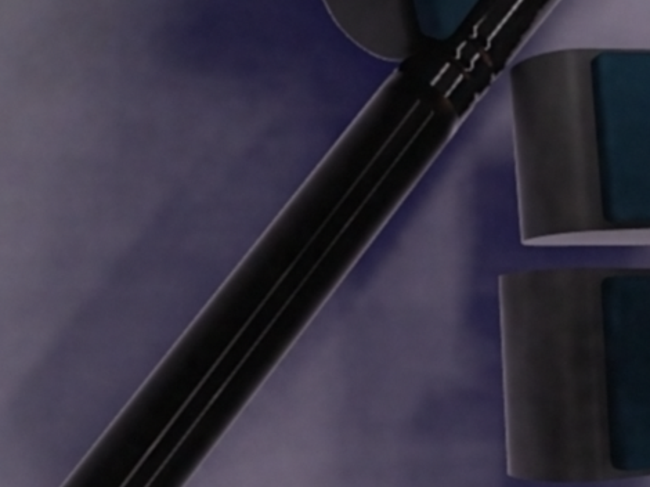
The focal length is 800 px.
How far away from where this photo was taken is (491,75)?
10.8 centimetres

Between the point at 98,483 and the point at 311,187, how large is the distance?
0.141 ft

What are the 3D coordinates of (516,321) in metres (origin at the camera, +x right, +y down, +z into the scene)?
(0.023, 0.009, 0.093)

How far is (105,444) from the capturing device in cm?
9.1

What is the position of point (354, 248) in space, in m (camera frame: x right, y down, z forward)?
(0.004, 0.001, 0.100)

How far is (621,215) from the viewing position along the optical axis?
10.1cm

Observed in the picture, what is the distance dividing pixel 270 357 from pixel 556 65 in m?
0.053

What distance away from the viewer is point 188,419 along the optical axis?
0.298ft

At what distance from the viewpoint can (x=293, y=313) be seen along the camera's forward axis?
9.6 centimetres

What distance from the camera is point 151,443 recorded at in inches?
3.53

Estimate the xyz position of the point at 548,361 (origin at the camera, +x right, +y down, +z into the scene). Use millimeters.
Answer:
(25, 13, 89)

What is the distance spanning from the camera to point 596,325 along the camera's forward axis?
0.090 m

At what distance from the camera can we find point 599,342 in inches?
3.52

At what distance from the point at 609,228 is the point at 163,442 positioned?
6.2 centimetres

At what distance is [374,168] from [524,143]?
0.023 metres

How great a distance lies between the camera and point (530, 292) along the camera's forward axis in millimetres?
92
